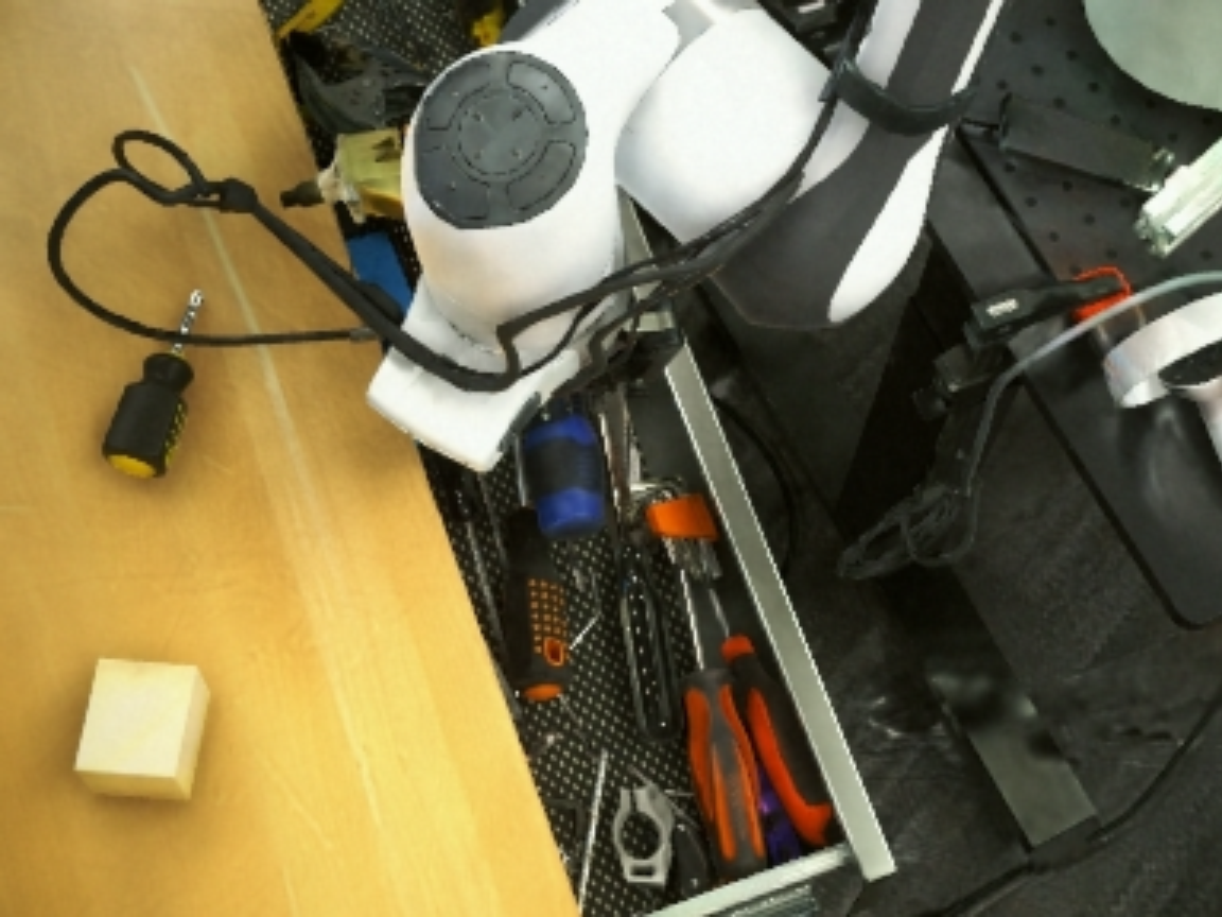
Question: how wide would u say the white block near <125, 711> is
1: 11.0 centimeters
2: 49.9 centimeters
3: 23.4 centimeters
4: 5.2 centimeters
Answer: 4

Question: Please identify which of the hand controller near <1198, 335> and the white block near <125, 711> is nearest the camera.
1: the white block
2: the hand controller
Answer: 1

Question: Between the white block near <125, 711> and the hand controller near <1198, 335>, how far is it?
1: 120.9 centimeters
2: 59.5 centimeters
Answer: 2

